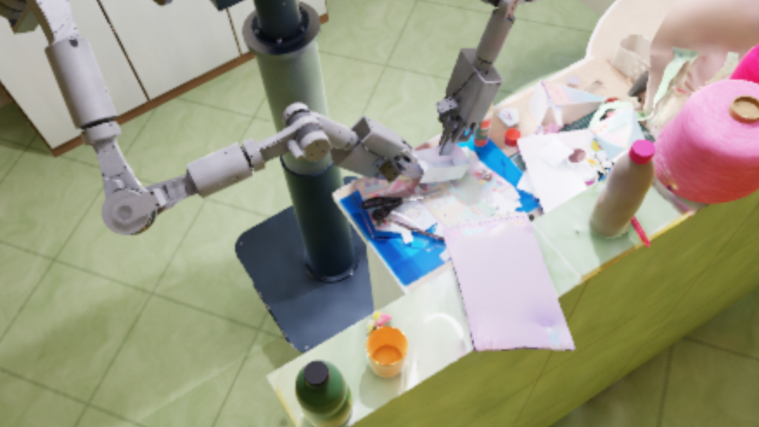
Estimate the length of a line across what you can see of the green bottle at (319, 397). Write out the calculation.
Physical size: about 7.1 cm
Edges: (301, 407), (349, 383)
Size in the image = sqrt((349 - 301)^2 + (407 - 383)^2) = 54 px
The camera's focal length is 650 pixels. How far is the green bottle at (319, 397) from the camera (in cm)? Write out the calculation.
Distance = focal length * physical size / size in the image = 650 * 7.1 / 54 = 85.5 cm
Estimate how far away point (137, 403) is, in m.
2.248
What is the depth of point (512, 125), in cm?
139.0
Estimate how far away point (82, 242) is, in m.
2.600
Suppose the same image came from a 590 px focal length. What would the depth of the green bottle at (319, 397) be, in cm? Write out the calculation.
Distance = focal length * physical size / size in the image = 590 * 7.1 / 54 = 77.6 cm
